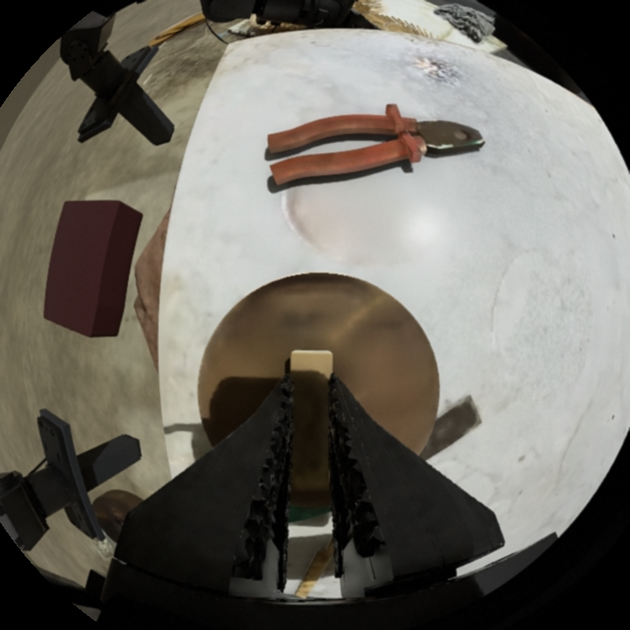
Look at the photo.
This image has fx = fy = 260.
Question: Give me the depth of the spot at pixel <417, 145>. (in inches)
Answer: 6.1 in

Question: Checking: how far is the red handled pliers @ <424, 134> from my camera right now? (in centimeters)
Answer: 16.0 cm

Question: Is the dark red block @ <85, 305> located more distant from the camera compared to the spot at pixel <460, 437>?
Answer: Yes

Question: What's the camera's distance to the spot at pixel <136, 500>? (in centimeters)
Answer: 35.2 cm

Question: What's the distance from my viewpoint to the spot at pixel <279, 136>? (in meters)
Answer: 0.165 m

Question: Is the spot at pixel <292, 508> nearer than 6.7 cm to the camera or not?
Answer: No

